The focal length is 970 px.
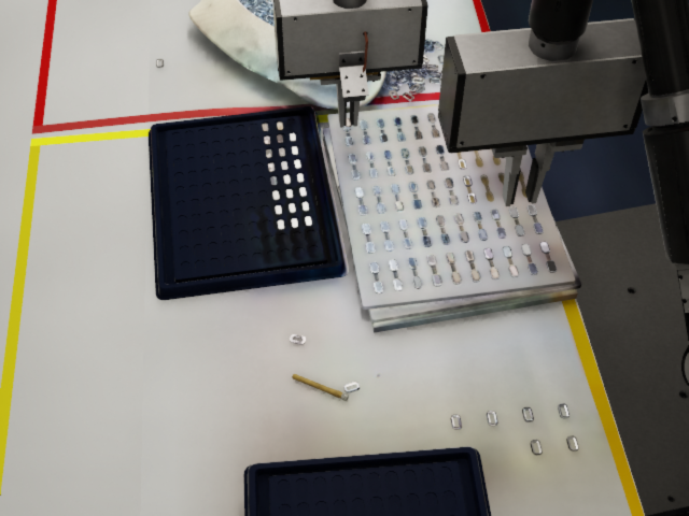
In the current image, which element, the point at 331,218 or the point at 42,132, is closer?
the point at 331,218

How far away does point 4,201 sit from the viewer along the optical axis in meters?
1.11

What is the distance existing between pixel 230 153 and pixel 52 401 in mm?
360

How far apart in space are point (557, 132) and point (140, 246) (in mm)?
502

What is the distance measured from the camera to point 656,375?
1402 mm

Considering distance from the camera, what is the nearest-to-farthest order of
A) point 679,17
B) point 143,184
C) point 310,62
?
1. point 679,17
2. point 310,62
3. point 143,184

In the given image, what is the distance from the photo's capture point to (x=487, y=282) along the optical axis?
1011 mm

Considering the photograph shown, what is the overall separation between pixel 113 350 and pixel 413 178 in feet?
1.25

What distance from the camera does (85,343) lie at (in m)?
0.99

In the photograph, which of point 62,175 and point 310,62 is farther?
point 62,175

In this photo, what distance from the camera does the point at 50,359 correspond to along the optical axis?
0.98 meters

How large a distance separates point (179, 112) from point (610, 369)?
2.339 feet

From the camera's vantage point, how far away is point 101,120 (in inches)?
46.90

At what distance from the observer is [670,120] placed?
0.65 metres

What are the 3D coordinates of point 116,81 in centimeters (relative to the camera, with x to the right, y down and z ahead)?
(-28.9, -22.5, 123.6)

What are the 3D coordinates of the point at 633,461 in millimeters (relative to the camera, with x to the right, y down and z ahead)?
(392, 277, 1320)

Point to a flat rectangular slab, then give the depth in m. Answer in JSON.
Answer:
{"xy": [450, 312], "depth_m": 1.002}

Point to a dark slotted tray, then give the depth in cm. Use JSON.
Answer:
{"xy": [205, 189], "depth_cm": 110.8}

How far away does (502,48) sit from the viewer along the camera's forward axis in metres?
0.72
